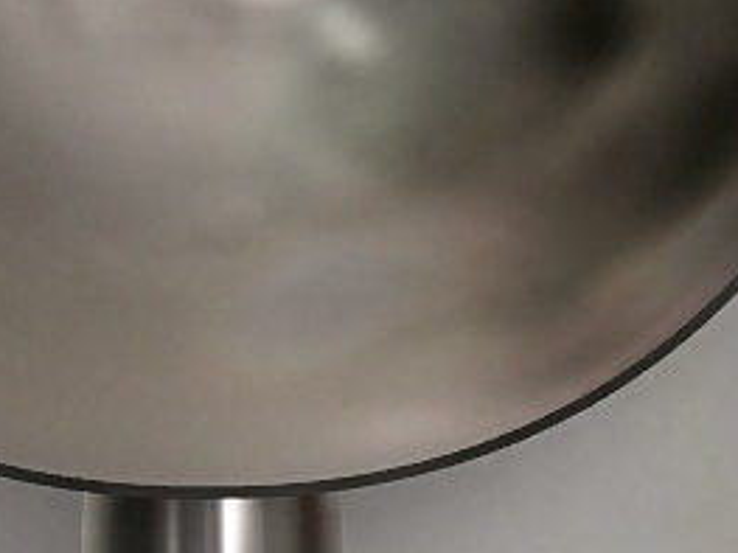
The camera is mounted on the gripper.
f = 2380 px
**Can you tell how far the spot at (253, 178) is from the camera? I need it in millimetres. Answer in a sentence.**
I'd estimate 196 mm.

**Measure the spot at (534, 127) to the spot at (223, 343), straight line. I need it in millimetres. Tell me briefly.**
Around 32 mm, point to point.

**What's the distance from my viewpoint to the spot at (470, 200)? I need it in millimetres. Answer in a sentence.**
It's about 190 mm away.

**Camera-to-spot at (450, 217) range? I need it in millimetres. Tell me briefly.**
Roughly 190 mm.

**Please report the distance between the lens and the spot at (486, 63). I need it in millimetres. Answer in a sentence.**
The camera is 197 mm from the spot at (486, 63).

